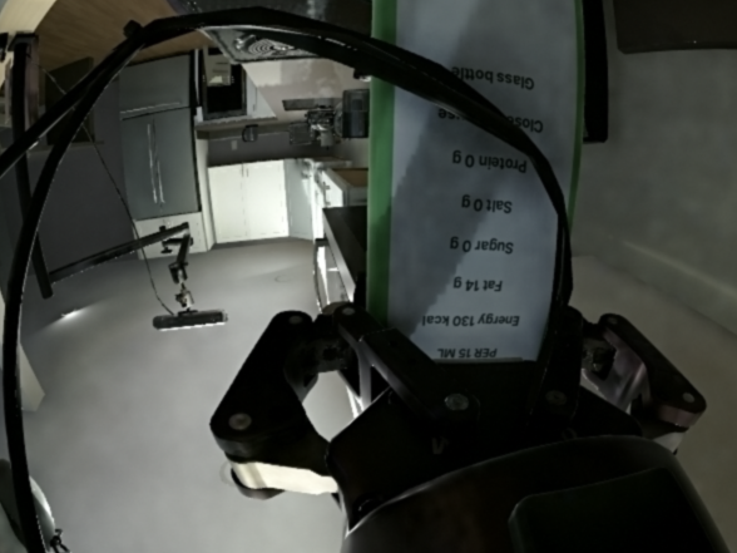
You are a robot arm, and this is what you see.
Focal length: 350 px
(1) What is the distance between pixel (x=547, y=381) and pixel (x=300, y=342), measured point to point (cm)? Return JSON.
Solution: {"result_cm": 7.4}
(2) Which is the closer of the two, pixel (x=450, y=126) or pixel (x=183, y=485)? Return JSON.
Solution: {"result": "pixel (x=450, y=126)"}
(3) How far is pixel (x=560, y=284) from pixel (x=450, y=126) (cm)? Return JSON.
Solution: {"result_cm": 5.4}
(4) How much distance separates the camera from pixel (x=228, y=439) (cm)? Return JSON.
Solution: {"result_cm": 6.8}
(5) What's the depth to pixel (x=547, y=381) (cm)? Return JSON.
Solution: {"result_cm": 7.8}
